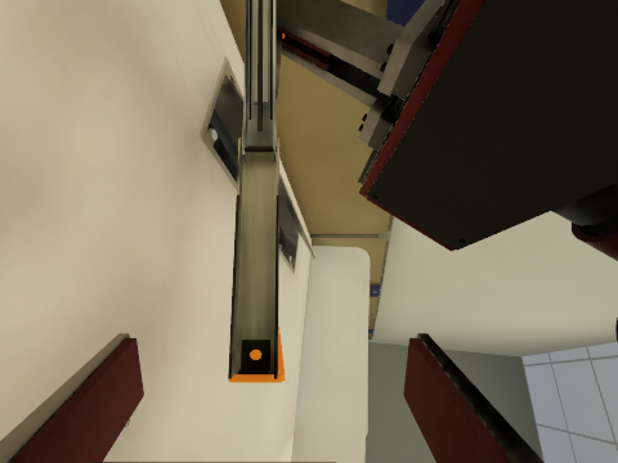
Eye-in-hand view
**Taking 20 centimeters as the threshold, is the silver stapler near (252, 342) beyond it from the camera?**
no

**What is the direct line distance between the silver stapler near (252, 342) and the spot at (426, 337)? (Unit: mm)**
59 millimeters

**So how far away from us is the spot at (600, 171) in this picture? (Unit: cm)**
10.3 centimeters

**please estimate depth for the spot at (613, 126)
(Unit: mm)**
90 millimeters

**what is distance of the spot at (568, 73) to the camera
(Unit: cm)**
8.5 centimeters

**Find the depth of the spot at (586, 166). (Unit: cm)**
10.4 centimeters

